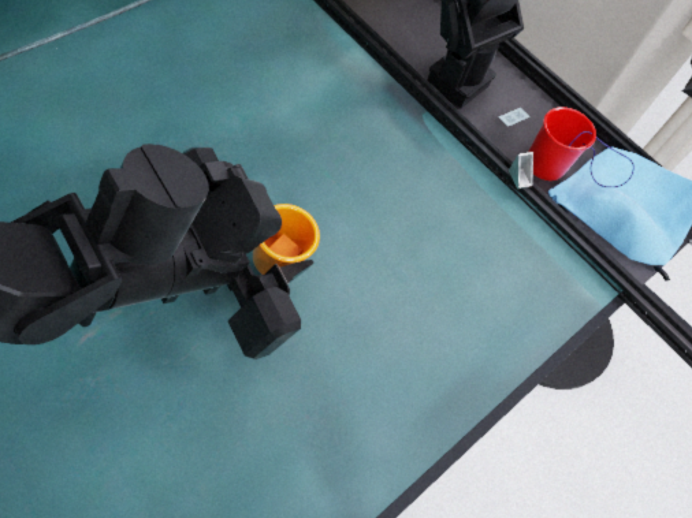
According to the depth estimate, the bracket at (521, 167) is 74 cm from the camera.
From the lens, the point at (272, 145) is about 73 cm away.
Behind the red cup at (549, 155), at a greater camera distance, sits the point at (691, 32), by 39 cm.
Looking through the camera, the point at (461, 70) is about 75 cm away.
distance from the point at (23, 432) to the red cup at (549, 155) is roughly 61 cm
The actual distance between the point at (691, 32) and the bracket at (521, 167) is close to 64 cm.
